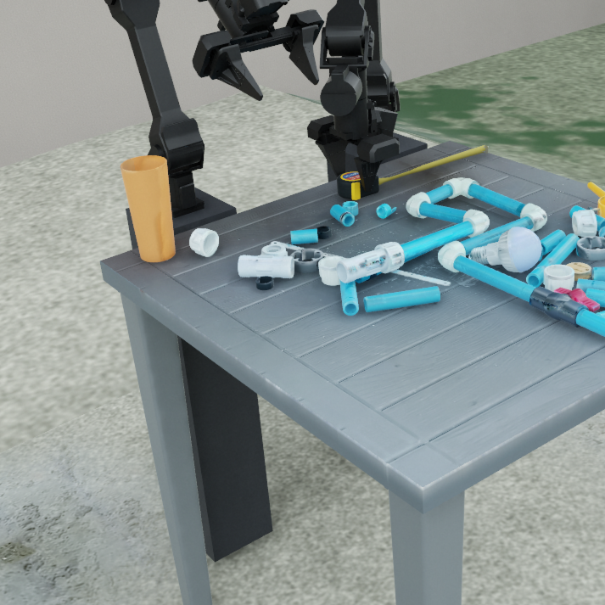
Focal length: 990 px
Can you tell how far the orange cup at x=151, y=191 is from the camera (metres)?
1.46 m
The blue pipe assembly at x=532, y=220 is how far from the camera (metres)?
1.50 m
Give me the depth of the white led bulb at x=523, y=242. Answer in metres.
1.37 m
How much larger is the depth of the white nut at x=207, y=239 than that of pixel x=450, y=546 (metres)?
0.45 m
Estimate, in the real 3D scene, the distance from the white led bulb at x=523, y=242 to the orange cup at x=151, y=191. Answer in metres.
0.54 m
